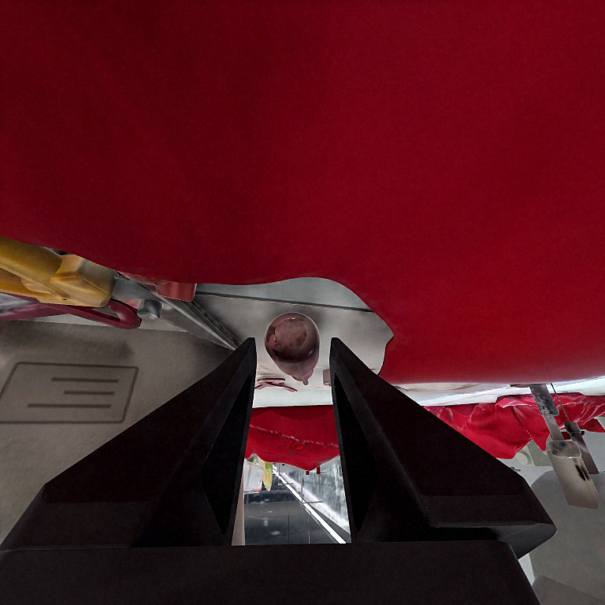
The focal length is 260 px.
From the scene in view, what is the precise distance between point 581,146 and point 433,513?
6.4 centimetres

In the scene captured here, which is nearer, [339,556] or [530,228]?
[339,556]

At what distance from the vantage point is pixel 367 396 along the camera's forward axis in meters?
0.065

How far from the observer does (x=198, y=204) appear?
0.151ft

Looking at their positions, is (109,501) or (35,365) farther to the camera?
(35,365)

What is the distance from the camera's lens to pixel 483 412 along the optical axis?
38.4 cm

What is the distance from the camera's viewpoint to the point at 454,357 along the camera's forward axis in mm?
95

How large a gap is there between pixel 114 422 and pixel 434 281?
0.419ft

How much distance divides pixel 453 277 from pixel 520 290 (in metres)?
0.021

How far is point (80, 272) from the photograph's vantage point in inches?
2.68

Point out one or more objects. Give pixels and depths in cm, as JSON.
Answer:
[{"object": "reddish tool handle", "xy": [294, 335], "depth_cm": 9.5}]

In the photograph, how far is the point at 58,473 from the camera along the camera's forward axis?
3.61 inches

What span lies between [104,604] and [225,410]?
0.040m

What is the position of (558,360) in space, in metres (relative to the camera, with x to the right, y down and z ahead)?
(0.094, 0.021, 0.094)

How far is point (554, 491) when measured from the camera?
19.5 cm

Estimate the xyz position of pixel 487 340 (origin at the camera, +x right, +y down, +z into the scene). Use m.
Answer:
(0.063, 0.013, 0.087)

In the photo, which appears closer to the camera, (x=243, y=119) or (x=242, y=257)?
(x=243, y=119)

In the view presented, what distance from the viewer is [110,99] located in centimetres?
3.2
